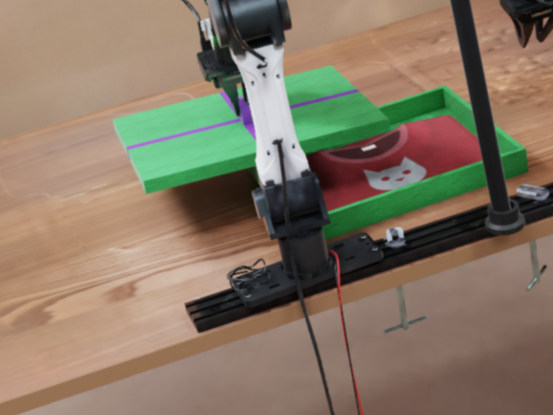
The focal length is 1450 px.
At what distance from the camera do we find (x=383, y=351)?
123.72 inches

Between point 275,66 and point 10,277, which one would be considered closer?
point 275,66

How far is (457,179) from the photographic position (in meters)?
2.103

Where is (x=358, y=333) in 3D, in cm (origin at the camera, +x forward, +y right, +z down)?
(321.9, 18.2, 27.9)

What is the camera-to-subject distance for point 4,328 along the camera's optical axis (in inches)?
79.56

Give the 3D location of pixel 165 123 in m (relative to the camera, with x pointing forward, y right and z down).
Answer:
(2.219, -0.169, -0.128)

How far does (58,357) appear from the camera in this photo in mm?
1931

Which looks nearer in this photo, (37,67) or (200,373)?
(37,67)

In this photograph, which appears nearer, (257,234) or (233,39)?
(233,39)

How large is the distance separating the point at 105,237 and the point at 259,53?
526mm

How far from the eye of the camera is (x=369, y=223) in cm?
208.4

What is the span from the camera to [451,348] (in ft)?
10.189

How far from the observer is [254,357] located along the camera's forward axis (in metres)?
3.211

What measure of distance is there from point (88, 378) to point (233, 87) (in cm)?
48.5

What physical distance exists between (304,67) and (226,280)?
702 mm

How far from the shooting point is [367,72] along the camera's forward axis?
2554mm

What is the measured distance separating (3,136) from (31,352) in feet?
2.377
